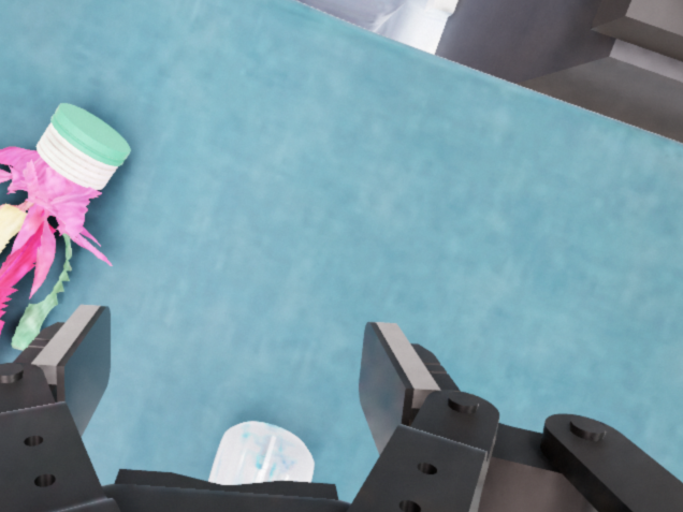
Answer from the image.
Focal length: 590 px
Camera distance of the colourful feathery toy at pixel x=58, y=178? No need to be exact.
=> 11 inches
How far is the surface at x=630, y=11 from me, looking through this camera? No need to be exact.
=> 13 inches
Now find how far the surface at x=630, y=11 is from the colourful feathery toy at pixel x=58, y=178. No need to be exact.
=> 11 inches
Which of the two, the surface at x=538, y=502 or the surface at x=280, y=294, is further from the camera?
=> the surface at x=280, y=294
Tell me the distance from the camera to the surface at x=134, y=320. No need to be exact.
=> 13 inches
